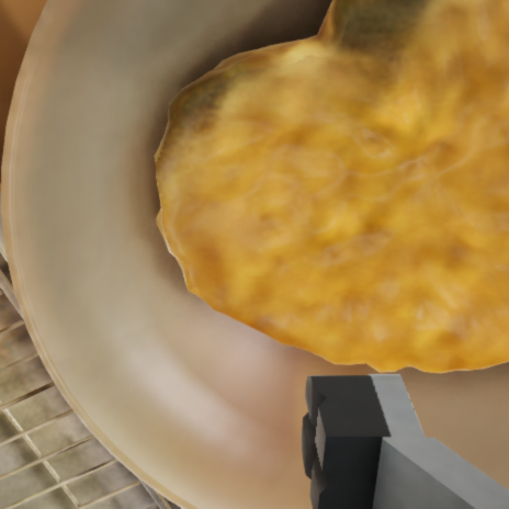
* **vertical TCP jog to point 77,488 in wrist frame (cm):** 13.6 down
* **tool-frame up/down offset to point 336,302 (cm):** 3.4 down
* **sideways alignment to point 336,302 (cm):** 5.0 to the right
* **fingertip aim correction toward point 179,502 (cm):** 1.0 to the right, then 8.8 down
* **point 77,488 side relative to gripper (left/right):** left
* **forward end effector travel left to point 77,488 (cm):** 12.3
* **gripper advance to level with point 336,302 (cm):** 8.2
